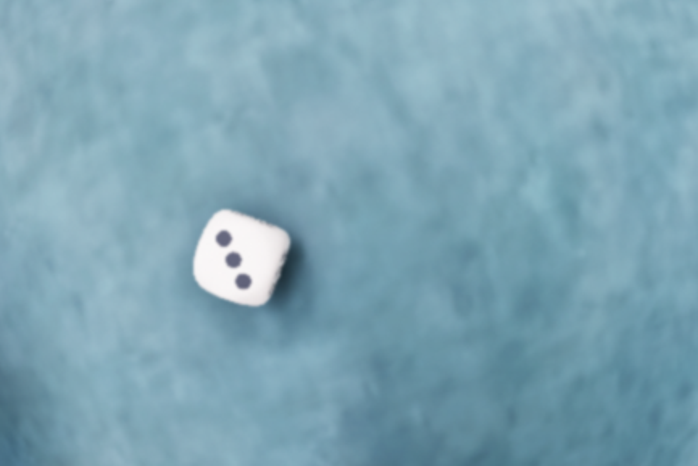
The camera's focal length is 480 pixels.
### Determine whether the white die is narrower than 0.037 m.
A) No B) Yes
B

